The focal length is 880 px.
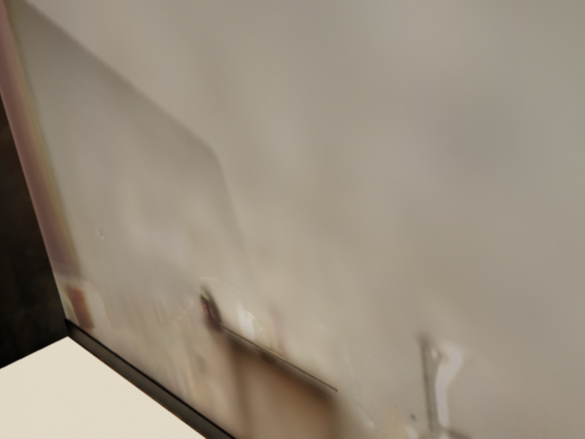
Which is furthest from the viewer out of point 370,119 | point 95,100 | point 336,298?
point 95,100

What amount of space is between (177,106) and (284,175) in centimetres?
63.5

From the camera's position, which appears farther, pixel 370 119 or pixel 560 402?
pixel 370 119

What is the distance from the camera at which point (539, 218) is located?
7.018 feet

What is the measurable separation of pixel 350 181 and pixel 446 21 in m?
0.681

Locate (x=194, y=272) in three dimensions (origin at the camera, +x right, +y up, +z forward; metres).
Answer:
(-0.419, -0.228, 3.762)

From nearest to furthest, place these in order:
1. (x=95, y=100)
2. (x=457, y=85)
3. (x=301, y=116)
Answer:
(x=457, y=85) → (x=301, y=116) → (x=95, y=100)

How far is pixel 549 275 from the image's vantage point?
2.184 meters

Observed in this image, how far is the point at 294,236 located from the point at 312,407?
0.760 meters

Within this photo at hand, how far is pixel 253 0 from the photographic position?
2.720 metres

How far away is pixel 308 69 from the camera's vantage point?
8.642ft

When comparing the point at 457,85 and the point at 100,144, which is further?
the point at 100,144

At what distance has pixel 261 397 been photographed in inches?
146.14

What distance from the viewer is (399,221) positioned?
8.410ft

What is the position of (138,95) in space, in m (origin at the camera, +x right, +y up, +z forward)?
(-0.621, 0.501, 3.555)

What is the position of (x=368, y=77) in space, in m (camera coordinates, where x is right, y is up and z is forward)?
(0.211, 0.395, 2.437)

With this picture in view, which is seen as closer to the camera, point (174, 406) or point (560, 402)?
point (560, 402)

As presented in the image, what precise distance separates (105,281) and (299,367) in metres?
1.650

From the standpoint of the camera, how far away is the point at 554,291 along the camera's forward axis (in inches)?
86.24

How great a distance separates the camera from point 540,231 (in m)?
2.153

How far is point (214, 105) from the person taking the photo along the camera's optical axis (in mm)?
3127

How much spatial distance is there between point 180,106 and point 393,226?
44.17 inches

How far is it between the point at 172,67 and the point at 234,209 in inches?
22.62
